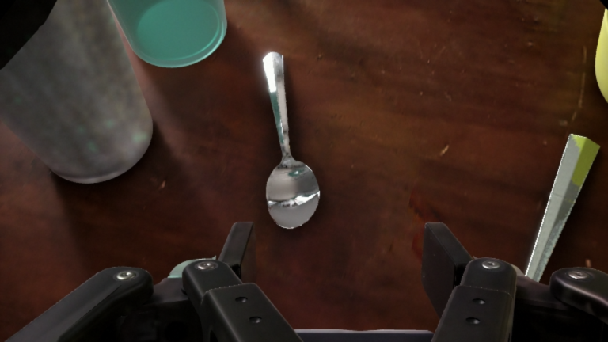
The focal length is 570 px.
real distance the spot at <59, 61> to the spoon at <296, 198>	5.6 inches.
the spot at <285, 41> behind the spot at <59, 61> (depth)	5.5 inches.
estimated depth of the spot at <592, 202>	12.6 inches.
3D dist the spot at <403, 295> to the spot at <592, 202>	4.8 inches.
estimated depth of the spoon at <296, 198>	12.7 inches.
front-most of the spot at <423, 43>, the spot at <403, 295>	The spot at <403, 295>.
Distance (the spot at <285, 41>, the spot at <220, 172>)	4.2 inches.
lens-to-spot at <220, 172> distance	13.2 inches.
